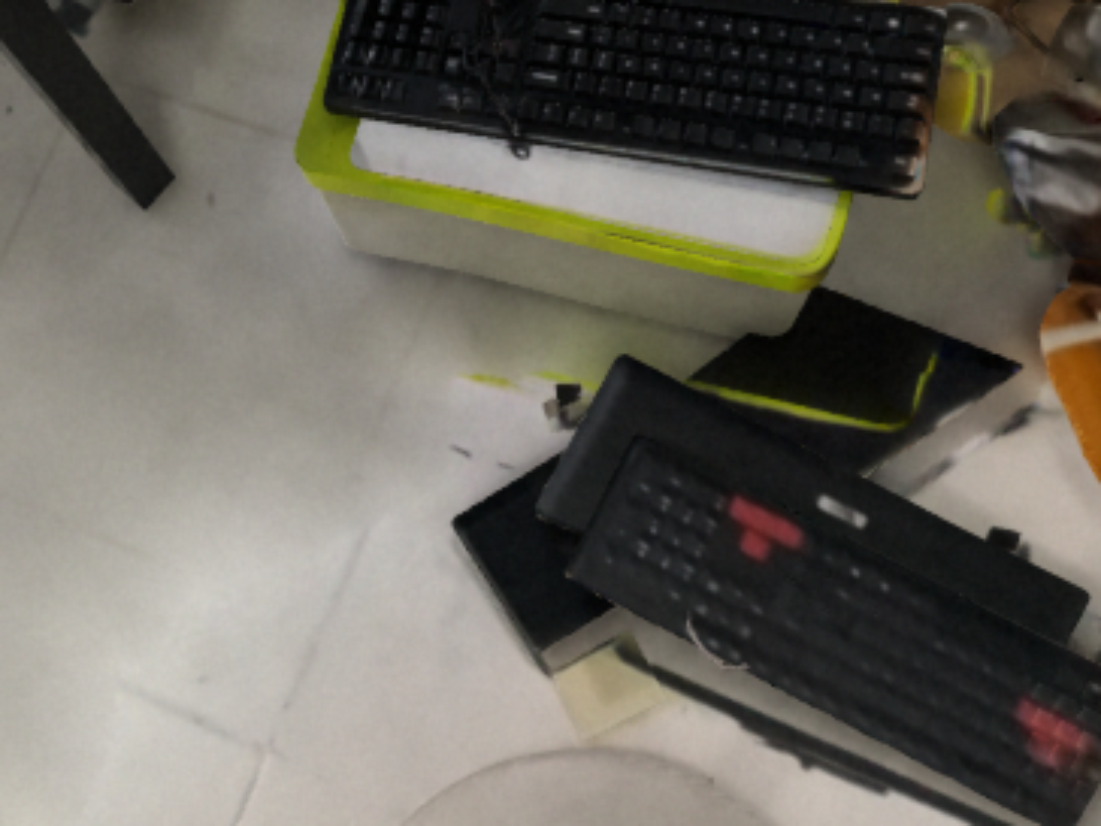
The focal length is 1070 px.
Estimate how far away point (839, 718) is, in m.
0.810
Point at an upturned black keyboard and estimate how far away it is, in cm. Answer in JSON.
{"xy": [890, 531], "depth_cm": 80.5}
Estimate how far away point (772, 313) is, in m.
0.807
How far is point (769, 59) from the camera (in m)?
0.740
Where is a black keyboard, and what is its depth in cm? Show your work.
Position in the image: (793, 62)
Opposite edges: (342, 23), (934, 106)
Apparent span = √((934 - 342)² + (106 - 23)²) = 598 px
Physical span ≈ 41.7 cm
Depth = focal length × physical span / apparent span = 1070 × 41.7 / 598 = 74.6 cm
